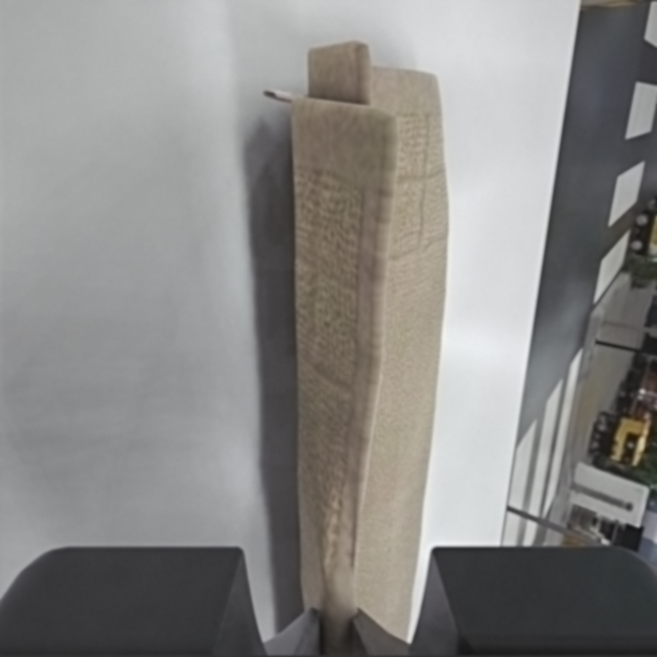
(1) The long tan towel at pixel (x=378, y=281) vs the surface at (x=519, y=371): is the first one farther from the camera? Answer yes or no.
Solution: no
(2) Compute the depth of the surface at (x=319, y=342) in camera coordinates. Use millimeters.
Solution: 140 millimeters
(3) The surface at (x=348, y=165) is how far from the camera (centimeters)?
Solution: 11.2 centimeters
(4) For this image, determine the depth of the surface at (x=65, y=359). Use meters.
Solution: 0.130 meters
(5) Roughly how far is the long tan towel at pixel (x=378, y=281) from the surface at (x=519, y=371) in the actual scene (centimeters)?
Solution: 43.5 centimeters
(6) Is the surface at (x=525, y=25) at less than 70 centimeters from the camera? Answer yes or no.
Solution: yes
